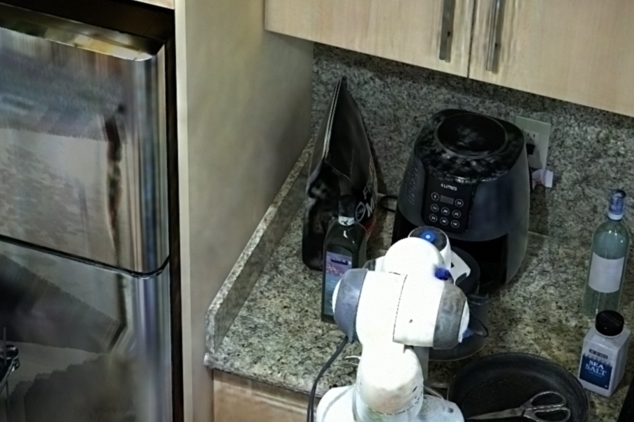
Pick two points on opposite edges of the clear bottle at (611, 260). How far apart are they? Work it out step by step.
True span ≈ 7.4 cm
Edge pixels: (589, 257), (626, 263)
Apparent span = √((626 − 589)² + (263 − 257)²) = 37 px
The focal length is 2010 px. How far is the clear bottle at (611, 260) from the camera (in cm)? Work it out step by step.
Distance from the camera = focal length × true span / apparent span = 2010 × 7.4 / 37 = 402.0 cm
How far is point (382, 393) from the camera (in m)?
3.214
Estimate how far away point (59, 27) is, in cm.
341.9
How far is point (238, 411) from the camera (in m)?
4.108
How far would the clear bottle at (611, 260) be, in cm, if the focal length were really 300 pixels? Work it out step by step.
Distance from the camera = focal length × true span / apparent span = 300 × 7.4 / 37 = 60.0 cm
